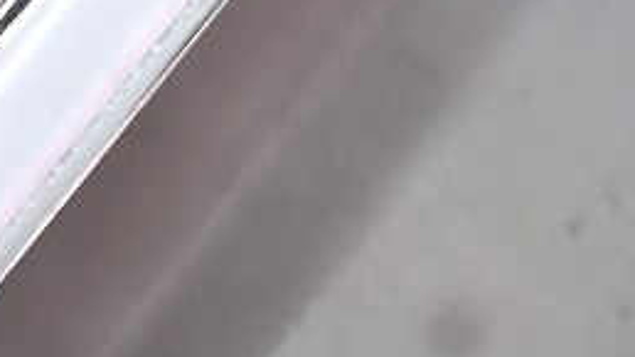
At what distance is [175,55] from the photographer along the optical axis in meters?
0.13

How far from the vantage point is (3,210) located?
0.12 metres

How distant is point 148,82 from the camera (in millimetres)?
127

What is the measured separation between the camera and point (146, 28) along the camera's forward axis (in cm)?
12.4

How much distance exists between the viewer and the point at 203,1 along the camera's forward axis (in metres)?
0.13

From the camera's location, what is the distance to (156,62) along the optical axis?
127 millimetres

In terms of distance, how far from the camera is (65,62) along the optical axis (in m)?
0.12
